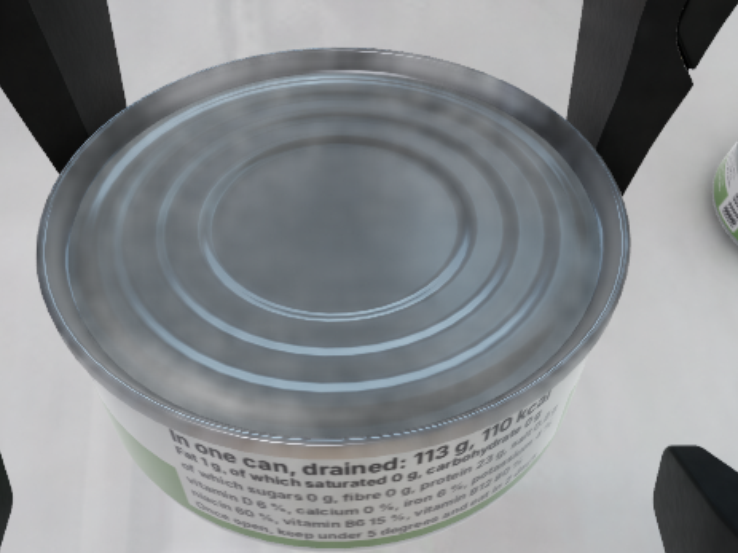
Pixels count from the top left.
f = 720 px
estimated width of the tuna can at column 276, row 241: 84 millimetres.
